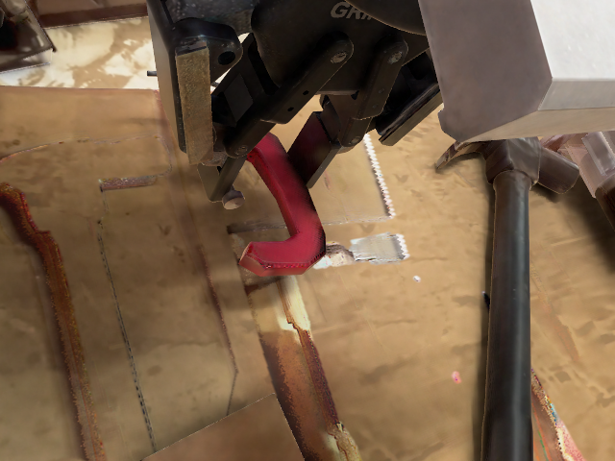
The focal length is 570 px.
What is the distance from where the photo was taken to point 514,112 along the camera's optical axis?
8.6 centimetres

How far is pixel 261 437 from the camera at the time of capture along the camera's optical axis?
22.9cm

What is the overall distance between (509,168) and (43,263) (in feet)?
0.934

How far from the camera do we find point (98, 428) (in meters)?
0.216

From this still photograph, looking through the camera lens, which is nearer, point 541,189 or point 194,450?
point 194,450

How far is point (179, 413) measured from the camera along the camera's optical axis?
0.231 metres

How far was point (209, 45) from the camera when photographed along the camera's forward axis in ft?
0.553

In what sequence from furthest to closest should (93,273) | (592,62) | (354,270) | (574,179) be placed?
1. (574,179)
2. (354,270)
3. (93,273)
4. (592,62)

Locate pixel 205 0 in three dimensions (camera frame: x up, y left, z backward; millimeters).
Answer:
(70, 31, -174)

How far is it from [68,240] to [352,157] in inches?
6.82

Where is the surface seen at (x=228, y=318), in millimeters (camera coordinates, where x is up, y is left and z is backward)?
(-40, 36, -262)

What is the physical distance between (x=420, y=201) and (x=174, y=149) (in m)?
0.154

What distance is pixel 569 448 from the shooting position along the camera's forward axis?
12.10 inches

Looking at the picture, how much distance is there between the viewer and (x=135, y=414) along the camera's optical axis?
224 mm

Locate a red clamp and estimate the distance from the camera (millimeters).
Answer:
(298, 206), 274 millimeters

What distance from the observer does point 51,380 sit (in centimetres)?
21.8

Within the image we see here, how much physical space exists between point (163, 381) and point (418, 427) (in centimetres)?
12.3

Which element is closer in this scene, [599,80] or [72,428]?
[599,80]
